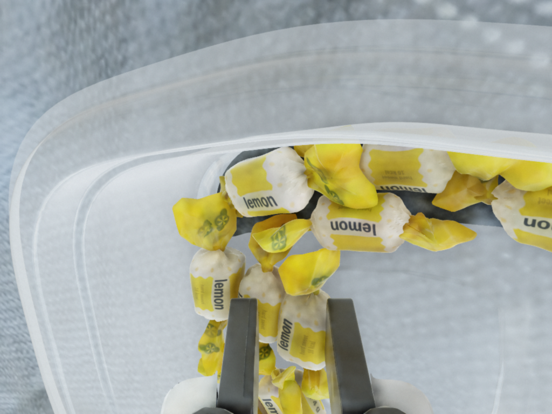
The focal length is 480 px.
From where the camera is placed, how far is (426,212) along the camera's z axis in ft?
0.401

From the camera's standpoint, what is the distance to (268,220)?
0.136 m

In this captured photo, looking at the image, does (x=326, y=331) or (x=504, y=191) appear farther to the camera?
(x=326, y=331)

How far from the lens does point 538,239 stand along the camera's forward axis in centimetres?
10.0

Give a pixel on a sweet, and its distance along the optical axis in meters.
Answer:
(311, 301), 0.135 meters

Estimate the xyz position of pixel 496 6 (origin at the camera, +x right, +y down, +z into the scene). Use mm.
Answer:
(45, -41, 99)

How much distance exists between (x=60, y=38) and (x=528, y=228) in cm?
14.1

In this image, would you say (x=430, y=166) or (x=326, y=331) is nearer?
(x=430, y=166)

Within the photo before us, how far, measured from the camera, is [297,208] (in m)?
0.121

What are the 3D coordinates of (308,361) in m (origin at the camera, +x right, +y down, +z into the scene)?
(0.009, 0.045, 0.138)

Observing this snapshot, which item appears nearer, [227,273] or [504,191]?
[504,191]

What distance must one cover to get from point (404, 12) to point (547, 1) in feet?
0.090

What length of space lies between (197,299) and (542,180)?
99 millimetres

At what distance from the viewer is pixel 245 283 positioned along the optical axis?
0.461 feet

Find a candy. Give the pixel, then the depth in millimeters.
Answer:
(266, 187), 120 millimeters

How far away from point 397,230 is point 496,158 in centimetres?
2.9

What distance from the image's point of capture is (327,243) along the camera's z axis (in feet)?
0.407

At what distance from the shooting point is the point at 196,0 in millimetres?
125

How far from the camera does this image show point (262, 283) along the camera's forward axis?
0.457ft
